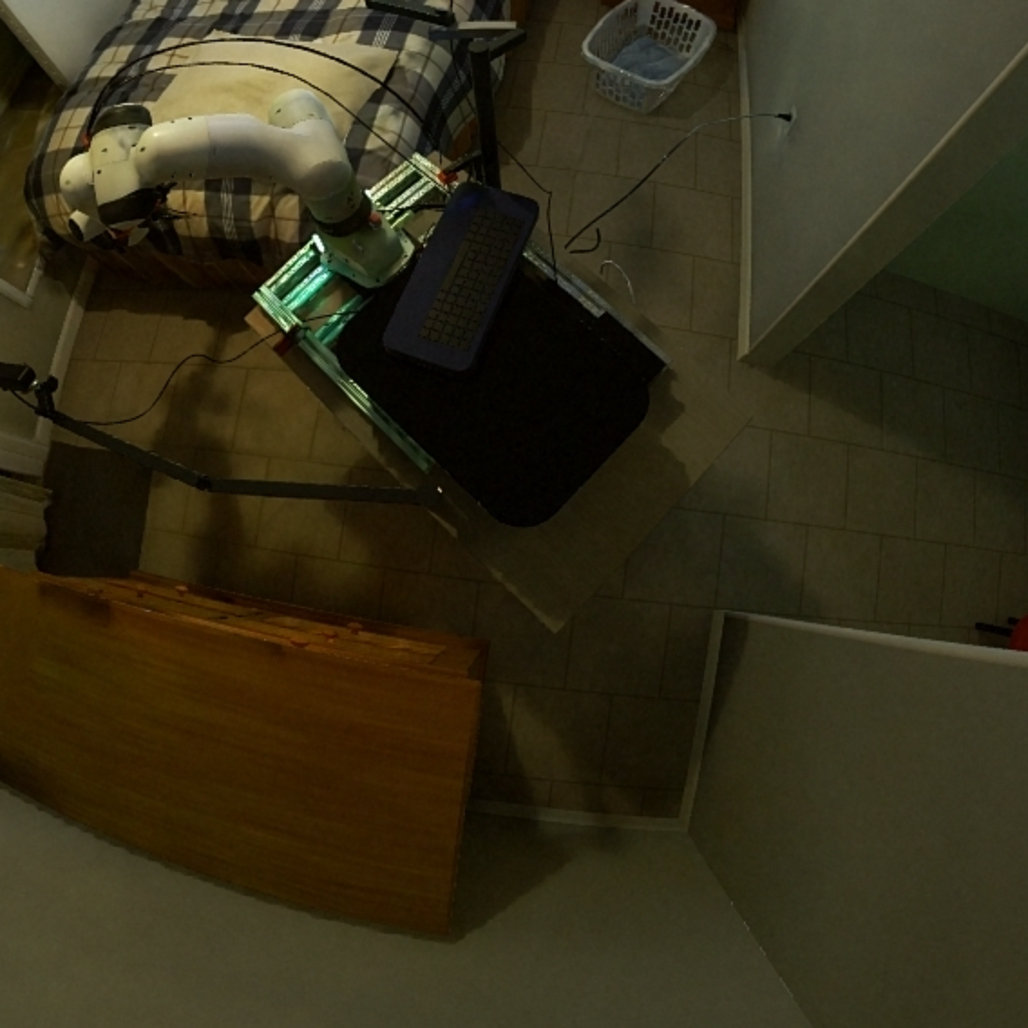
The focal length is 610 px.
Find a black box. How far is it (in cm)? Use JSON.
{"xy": [522, 377], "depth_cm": 103.4}
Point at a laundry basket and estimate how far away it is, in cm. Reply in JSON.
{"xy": [652, 95], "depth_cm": 197.3}
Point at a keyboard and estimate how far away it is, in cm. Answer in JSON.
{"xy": [482, 274], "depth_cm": 103.1}
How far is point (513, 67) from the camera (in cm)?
214.6
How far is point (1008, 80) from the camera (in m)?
0.591
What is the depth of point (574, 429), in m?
1.024
